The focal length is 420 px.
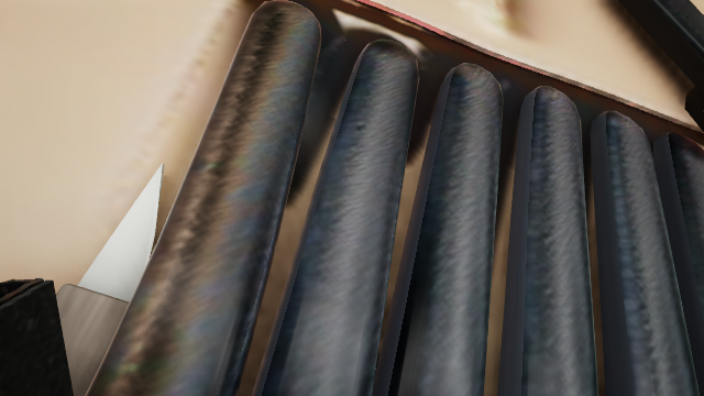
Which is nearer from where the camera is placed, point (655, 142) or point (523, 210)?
point (523, 210)

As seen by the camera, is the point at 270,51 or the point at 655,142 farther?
the point at 655,142

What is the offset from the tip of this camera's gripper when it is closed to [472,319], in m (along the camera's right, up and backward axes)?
(0.022, -0.009, -0.007)

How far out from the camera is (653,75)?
0.180 meters

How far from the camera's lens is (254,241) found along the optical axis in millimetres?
93

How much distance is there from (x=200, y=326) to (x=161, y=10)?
10.0cm

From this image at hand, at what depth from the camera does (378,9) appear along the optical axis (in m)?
0.155

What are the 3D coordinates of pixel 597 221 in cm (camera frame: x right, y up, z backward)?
(7.9, -0.8, -13.5)

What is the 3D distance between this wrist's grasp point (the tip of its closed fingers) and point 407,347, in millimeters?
14

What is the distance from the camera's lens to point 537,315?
104 millimetres

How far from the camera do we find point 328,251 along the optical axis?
0.318ft

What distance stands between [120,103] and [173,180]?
27 millimetres

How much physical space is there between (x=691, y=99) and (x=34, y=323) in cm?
22.4

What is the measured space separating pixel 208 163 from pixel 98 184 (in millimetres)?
29

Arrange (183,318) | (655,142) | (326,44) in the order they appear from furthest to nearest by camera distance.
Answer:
(655,142) → (326,44) → (183,318)

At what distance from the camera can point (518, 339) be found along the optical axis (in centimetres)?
10.3

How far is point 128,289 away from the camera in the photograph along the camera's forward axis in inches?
3.65

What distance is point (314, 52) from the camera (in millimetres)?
129

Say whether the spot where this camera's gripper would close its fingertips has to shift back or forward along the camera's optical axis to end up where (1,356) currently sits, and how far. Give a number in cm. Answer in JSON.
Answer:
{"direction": "back", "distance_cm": 3.6}

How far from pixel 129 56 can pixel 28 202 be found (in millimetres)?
49

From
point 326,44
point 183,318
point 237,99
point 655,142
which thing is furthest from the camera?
point 655,142

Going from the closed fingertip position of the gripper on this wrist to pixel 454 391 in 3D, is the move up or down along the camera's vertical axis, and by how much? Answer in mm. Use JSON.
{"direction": "down", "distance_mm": 21}

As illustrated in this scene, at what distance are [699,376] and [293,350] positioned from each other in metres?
0.113

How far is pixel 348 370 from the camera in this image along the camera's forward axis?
86 mm

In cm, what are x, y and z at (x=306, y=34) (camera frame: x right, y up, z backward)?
(-1.4, 5.0, -12.9)

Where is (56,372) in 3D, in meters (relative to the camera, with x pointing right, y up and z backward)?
(-0.047, -0.028, -0.067)

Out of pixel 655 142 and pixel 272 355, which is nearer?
pixel 272 355
